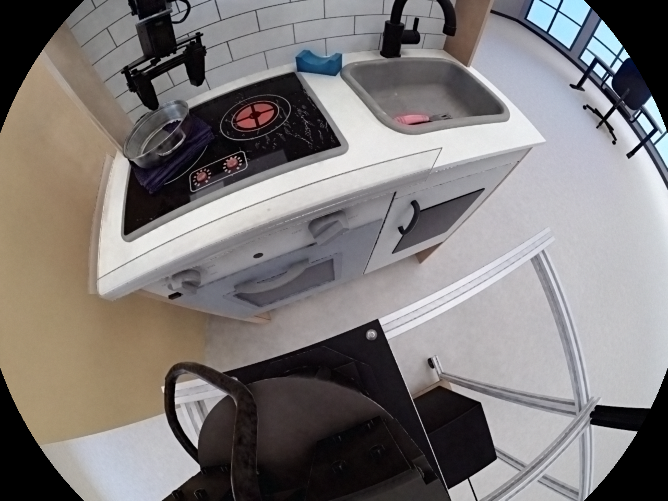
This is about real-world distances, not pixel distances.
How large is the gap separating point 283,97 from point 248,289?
272 mm

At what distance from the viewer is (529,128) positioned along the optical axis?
266mm

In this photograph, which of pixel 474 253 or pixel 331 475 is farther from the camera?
pixel 474 253

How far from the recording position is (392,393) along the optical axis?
0.545ft

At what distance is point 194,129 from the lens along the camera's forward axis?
23.7cm

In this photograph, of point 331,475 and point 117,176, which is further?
point 117,176

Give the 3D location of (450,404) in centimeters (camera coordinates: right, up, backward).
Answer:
(29.9, -39.7, -49.1)

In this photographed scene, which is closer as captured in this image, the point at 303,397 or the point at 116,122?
the point at 303,397

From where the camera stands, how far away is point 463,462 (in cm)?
36.5

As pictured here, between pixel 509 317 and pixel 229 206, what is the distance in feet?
3.529

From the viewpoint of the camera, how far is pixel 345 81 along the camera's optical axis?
0.283 meters

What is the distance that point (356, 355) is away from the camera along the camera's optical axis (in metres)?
0.177

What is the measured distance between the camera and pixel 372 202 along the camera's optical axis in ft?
0.908

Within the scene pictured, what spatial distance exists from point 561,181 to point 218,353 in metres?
2.128

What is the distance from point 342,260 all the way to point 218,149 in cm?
27.5

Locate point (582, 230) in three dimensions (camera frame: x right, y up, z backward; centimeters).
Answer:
(154.4, 12.5, -94.6)

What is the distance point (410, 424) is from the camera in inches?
6.13
